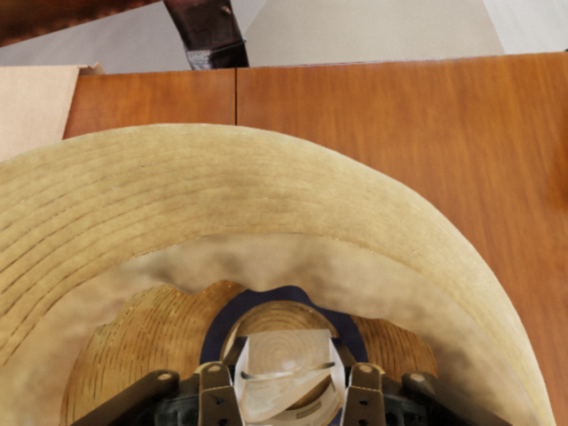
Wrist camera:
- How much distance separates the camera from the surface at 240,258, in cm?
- roughly 9.9 cm
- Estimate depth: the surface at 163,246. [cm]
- roughly 9.8 cm
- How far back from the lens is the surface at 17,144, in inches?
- roughly 8.3 in
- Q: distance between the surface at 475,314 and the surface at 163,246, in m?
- roughly 0.130 m
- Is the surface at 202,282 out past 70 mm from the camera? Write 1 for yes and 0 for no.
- 1
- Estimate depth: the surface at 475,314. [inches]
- roughly 3.8 in
